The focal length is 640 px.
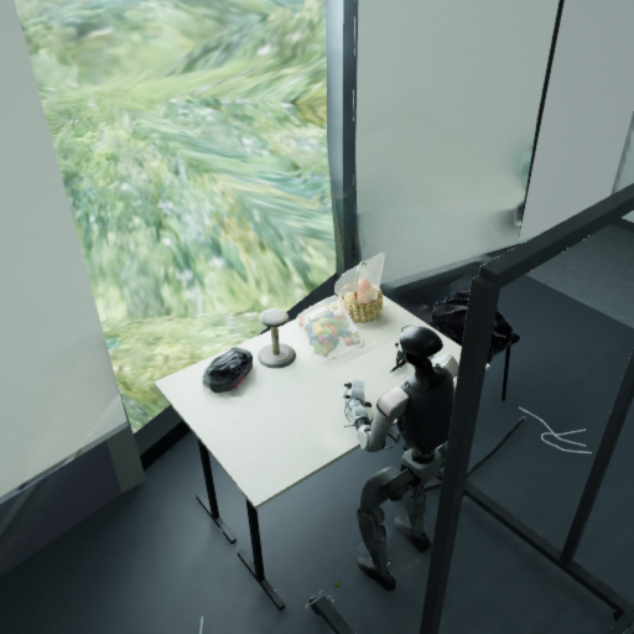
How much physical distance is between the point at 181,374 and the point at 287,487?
0.774 metres

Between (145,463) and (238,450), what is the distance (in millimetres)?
1122

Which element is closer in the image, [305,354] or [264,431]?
[264,431]

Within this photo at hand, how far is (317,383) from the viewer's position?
266.3cm

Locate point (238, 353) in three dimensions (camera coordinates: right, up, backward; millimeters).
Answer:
(-330, -153, -2665)

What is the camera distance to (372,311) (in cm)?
297.8

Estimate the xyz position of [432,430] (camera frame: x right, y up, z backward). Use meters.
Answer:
(0.405, -0.396, -2.222)

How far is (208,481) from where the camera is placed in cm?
284.9

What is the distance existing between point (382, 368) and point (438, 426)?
1.781 ft

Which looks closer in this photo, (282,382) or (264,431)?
(264,431)

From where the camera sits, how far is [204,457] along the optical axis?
9.055 feet

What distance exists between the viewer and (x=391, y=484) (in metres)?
2.333

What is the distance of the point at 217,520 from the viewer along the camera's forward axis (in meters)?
3.007

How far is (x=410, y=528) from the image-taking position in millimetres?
2900

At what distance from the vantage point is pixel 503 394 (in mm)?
3642

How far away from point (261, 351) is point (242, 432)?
47.9 cm

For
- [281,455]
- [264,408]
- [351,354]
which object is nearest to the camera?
[281,455]

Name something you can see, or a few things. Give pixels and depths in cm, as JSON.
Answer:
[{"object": "tan wicker basket", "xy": [351, 308], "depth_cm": 296.6}, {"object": "stand", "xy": [266, 357], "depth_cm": 277.5}]
